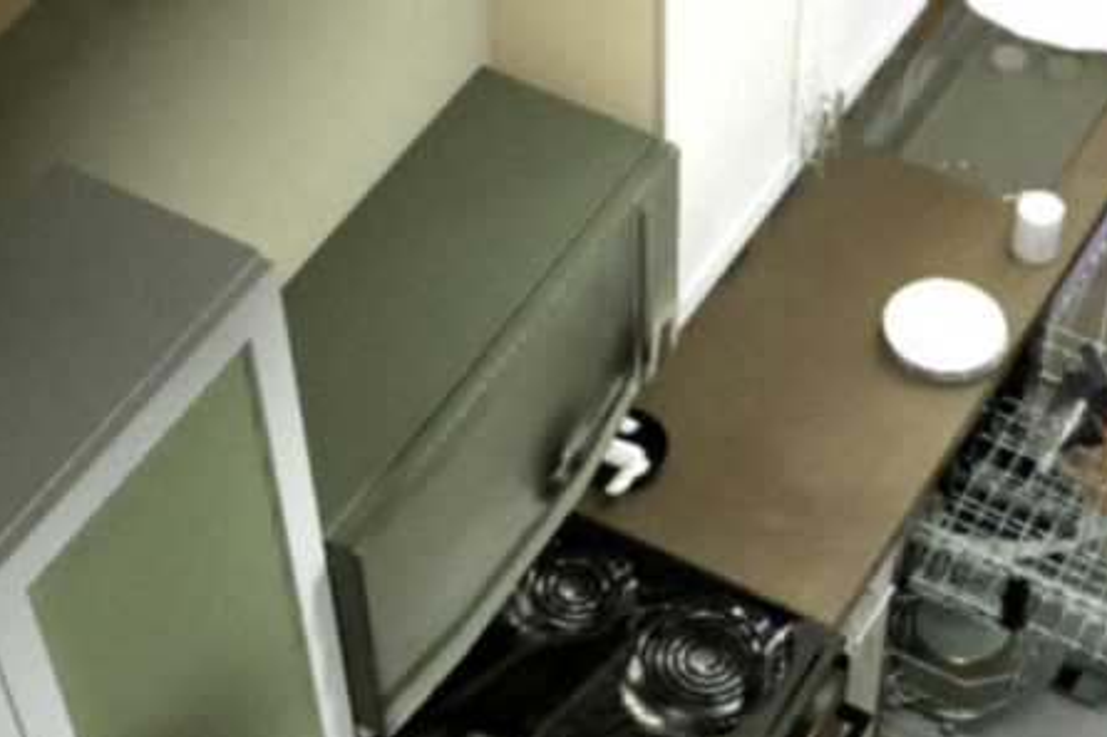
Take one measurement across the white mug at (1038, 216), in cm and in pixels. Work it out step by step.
Actual size ≈ 12.0 cm
Opposite edges: (1035, 262), (1041, 191)
Apparent size = √((1041 - 1035)² + (262 - 191)²) = 71 px
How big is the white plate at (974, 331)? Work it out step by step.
Actual size ≈ 20.3 cm
Opposite edges: (883, 325), (1005, 325)
Apparent size = 1005 - 883 = 122 px
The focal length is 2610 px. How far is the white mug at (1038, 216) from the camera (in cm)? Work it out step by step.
Depth = focal length · actual size / apparent size = 2610 · 12.0 / 71 = 441.1 cm
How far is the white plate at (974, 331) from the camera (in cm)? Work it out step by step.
Depth = focal length · actual size / apparent size = 2610 · 20.3 / 122 = 434.3 cm
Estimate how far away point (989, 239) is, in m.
4.491
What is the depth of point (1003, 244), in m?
4.486
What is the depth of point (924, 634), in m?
4.623
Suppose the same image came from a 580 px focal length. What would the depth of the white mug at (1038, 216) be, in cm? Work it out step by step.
Depth = focal length · actual size / apparent size = 580 · 12.0 / 71 = 98.0 cm
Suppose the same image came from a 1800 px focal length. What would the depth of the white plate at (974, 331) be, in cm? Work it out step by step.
Depth = focal length · actual size / apparent size = 1800 · 20.3 / 122 = 299.5 cm
